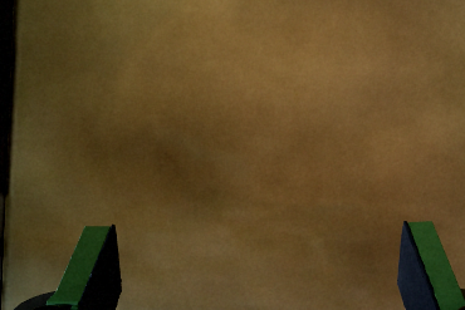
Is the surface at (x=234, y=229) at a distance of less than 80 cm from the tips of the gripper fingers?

Yes.

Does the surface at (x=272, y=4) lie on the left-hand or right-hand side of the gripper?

Right.

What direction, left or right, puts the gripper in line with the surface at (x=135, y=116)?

Left.

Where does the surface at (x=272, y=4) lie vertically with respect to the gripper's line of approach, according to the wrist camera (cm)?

Up by 3.3 cm.

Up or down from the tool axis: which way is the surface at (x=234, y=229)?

Down.

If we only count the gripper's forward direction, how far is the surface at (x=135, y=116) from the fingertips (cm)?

About 27.4 cm.

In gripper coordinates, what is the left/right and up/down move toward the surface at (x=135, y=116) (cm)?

Left by 9.1 cm and down by 5.0 cm.

